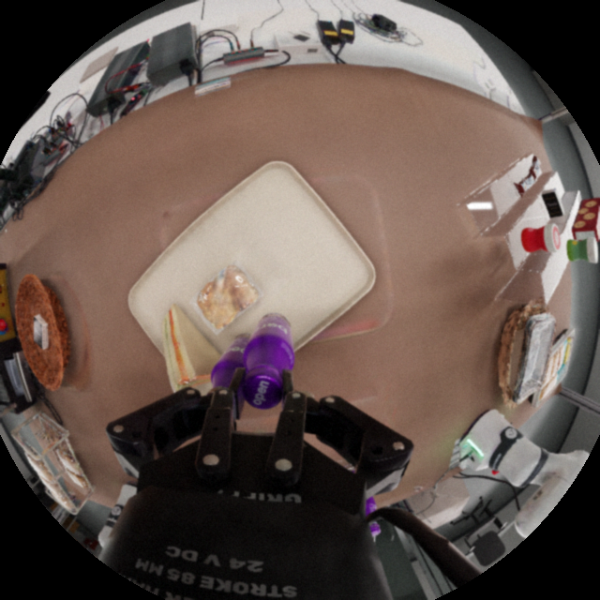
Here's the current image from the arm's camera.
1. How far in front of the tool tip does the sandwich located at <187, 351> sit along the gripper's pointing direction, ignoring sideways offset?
approx. 12.6 centimeters
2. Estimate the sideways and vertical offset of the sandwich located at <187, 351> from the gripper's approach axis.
left: 11.7 centimeters, down: 2.2 centimeters
